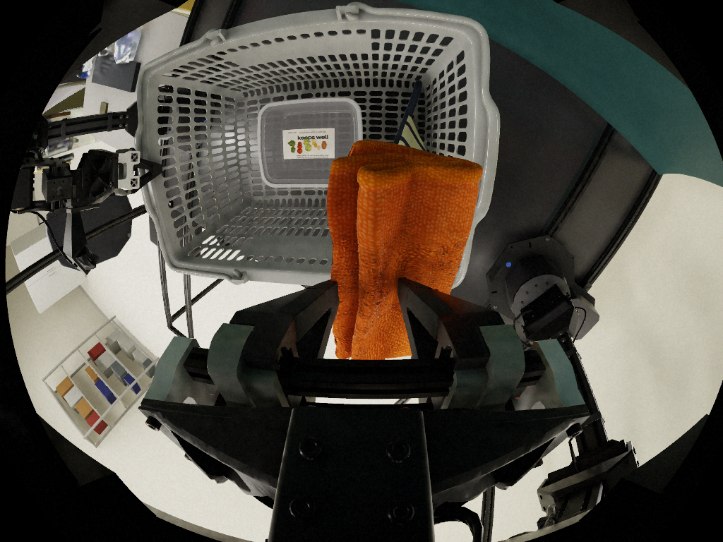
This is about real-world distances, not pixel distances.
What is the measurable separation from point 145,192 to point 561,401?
0.48 m

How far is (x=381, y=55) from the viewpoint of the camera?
0.30 metres

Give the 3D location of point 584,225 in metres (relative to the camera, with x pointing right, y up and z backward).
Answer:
(0.472, 0.096, -0.446)

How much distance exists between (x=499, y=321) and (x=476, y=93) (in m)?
0.26

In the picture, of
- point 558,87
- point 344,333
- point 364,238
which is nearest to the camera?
point 364,238

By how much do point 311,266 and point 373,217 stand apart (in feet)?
0.84

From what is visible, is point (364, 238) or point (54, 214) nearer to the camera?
point (364, 238)

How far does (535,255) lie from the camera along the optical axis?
483 millimetres

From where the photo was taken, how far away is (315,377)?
0.08m

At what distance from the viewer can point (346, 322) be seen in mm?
187

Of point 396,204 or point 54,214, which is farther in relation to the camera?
point 54,214

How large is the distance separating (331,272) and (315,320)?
40 mm

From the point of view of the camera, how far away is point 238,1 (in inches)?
14.96

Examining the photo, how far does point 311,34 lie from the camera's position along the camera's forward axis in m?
0.23

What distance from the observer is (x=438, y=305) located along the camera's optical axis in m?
0.10

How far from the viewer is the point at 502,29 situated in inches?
11.49

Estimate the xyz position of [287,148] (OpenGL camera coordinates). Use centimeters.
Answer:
(-12.6, 20.9, -42.8)
